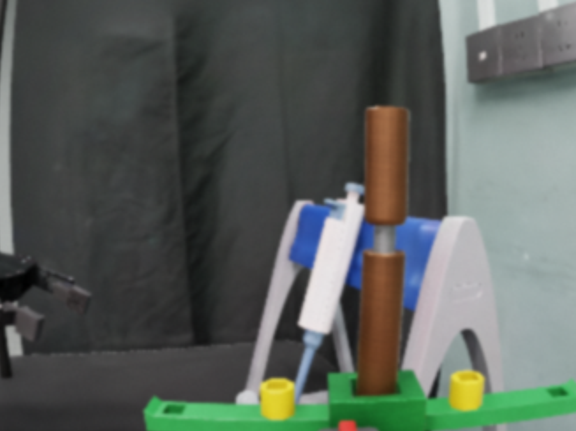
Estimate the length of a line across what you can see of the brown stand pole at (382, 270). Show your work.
Real size ≈ 10.5 cm
Edges: (378, 395), (388, 107)
Size in the image = √((388 − 378)² + (395 − 107)²) = 288 px
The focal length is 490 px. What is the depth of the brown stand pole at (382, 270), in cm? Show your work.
Depth = focal length × real size / size in the image = 490 × 10.5 / 288 = 17.9 cm
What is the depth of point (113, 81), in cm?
72.1
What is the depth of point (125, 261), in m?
0.77
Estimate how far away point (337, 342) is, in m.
0.62
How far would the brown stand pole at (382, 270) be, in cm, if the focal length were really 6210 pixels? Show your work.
Depth = focal length × real size / size in the image = 6210 × 10.5 / 288 = 226.4 cm
